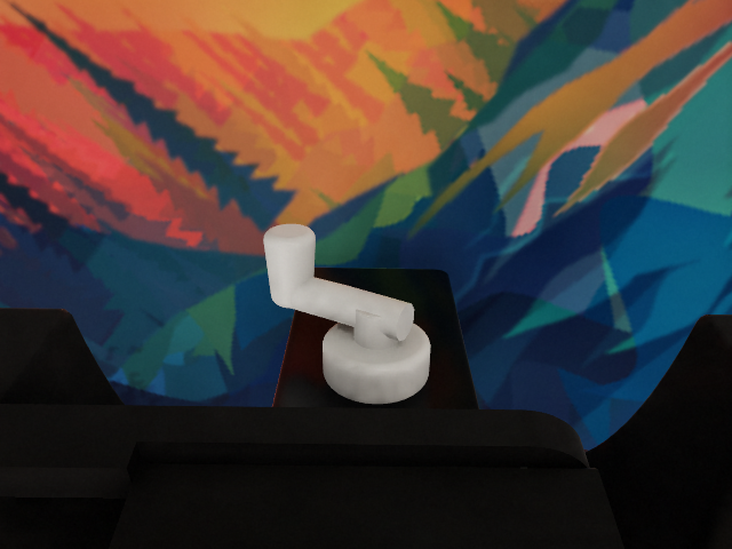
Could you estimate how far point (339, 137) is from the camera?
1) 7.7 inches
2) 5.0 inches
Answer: 1
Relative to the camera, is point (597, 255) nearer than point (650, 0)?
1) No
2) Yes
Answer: 1
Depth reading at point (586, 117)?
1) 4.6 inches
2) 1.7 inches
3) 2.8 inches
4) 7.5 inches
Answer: 4
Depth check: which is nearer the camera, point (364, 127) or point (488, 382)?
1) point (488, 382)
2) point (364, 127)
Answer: 2
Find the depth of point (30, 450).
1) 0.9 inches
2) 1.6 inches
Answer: 2
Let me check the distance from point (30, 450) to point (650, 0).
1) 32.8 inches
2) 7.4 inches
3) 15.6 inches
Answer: 2
